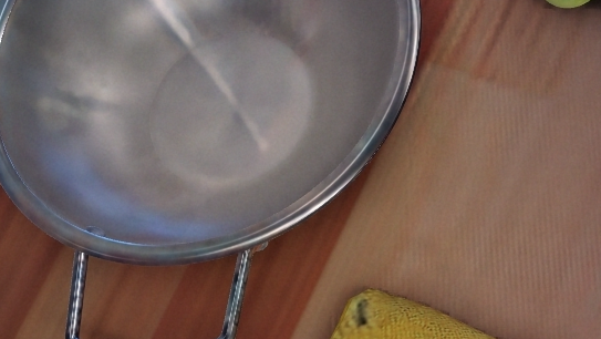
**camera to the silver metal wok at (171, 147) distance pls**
approx. 37.7 cm

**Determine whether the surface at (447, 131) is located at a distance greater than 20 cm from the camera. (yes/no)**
yes

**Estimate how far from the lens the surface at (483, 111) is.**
approx. 35.9 cm

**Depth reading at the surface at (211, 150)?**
approx. 37.3 cm

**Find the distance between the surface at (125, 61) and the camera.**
approx. 38.7 cm

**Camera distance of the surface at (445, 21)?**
approx. 37.0 cm

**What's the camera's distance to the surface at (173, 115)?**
approx. 38.0 cm

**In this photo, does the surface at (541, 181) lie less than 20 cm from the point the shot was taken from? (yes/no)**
no

